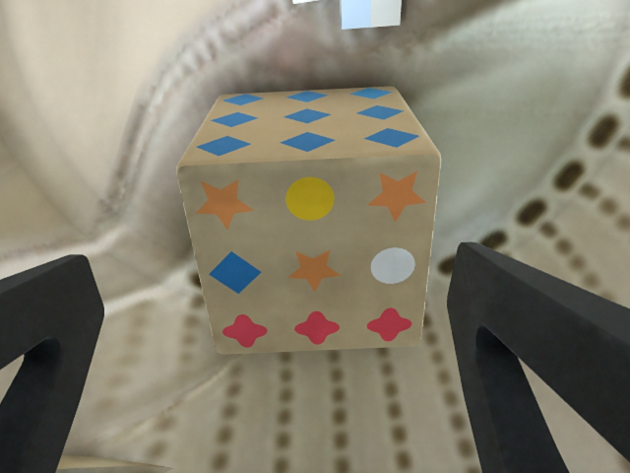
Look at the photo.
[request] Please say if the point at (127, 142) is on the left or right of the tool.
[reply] Left.
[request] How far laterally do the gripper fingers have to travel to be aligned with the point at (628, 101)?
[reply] 10.2 cm to the right.
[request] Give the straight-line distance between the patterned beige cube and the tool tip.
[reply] Roughly 2.1 cm.
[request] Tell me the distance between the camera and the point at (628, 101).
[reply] Roughly 13.5 cm.
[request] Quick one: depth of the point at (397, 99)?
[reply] Roughly 12.6 cm.
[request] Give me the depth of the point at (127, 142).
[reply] Roughly 14.8 cm.
